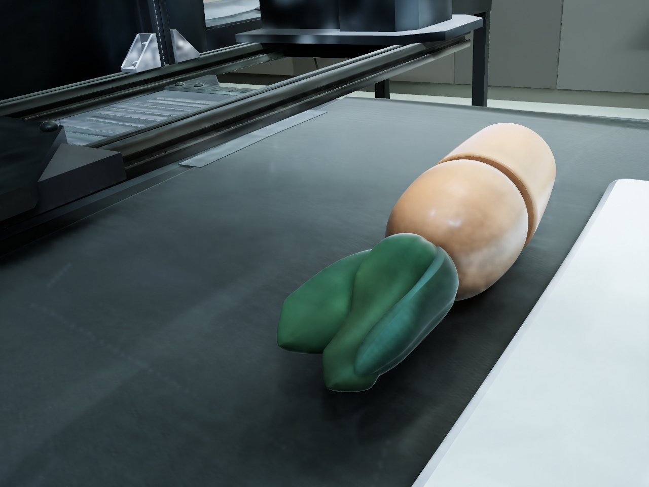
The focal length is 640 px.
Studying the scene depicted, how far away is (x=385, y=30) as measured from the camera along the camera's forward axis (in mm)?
596

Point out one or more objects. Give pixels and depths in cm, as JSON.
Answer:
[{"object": "toy carrot", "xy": [358, 304], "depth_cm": 15.3}]

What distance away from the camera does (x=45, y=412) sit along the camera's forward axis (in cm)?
16.5

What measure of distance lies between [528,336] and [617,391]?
2.8cm

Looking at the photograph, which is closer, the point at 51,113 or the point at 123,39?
the point at 51,113

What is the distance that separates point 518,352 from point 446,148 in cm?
20.0

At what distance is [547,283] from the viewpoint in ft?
0.676

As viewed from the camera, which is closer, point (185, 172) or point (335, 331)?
point (335, 331)

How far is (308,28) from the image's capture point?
66.3 centimetres

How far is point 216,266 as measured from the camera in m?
0.235

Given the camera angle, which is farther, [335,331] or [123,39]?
[123,39]

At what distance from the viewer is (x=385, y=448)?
144 millimetres

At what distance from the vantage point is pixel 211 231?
265 mm

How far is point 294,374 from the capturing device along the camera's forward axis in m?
0.172

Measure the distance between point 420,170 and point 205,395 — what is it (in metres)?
0.184

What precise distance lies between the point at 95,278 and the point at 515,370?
0.496 feet

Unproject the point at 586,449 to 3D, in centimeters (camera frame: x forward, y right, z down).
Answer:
(13.0, 5.3, 4.1)

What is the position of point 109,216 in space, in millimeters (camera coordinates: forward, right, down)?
(288, -96, -12)
